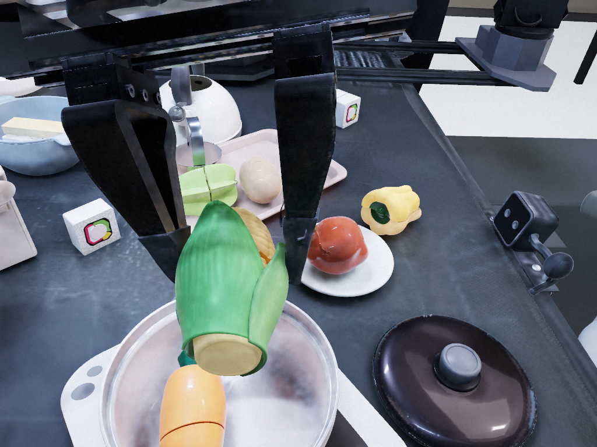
the spot at pixel (34, 359) distance from lens (centimeters) = 32.1
estimated depth of the corn located at (222, 333) (centimeters) = 14.6
camera proximity the red toy fruit located at (335, 254) vs the dark pot lid located at (439, 390) = dark pot lid
direct distance the white sushi slice located at (91, 229)–the red toy fruit located at (335, 254) (centimeters) = 21.8
depth gap the white sushi slice located at (91, 229) vs the spot at pixel (3, 425) (centimeters) = 11.4
far object the spot at pixel (280, 22) vs the yellow-orange toy located at (384, 205) = yellow-orange toy located at (384, 205)
real distance the corn located at (222, 333) to the dark pot lid located at (439, 390) (centimeters) = 21.3
farther from viewpoint the spot at pixel (22, 74) vs the spot at pixel (536, 81) = spot at pixel (536, 81)
